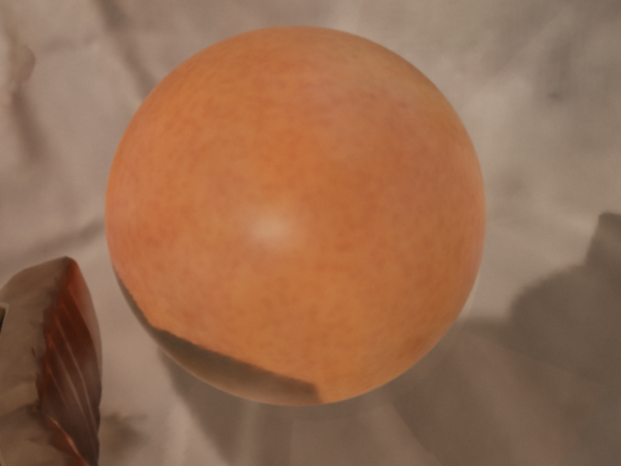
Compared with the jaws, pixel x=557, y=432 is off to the right.
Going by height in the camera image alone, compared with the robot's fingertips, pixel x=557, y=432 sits lower.
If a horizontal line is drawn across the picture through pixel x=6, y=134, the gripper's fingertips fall below it.
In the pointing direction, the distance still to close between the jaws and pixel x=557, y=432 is 0.3in.
